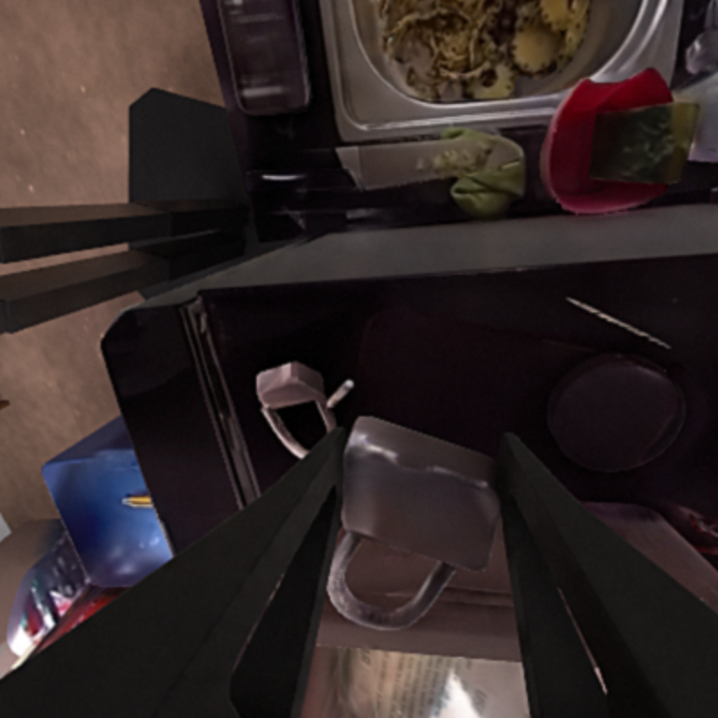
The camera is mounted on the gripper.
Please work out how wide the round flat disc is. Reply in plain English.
Close to 2.6 in.
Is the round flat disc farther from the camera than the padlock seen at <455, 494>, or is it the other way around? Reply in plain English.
The round flat disc is deeper.
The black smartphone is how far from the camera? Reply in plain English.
That's 16.2 in.
